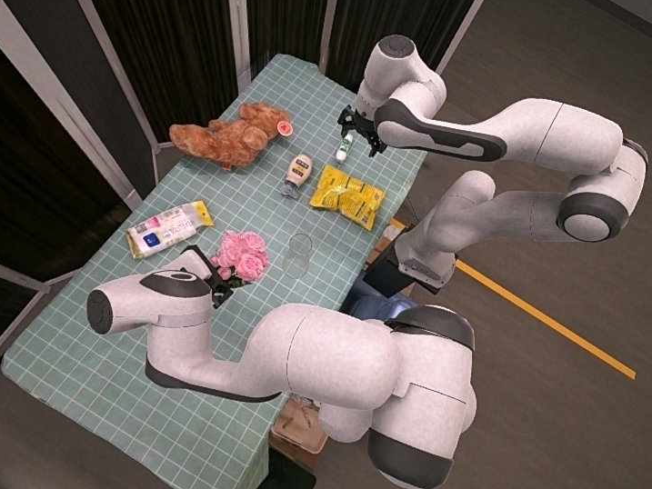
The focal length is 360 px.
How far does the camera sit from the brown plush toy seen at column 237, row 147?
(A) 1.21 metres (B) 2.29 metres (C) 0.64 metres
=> (A) 1.21 metres
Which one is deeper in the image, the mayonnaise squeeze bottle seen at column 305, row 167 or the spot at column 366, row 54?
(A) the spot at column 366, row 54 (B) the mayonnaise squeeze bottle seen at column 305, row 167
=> (A) the spot at column 366, row 54
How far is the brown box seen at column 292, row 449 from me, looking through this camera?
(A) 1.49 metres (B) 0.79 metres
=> (A) 1.49 metres
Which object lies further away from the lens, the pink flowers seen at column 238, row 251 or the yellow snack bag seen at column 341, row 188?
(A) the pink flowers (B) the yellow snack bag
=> (B) the yellow snack bag
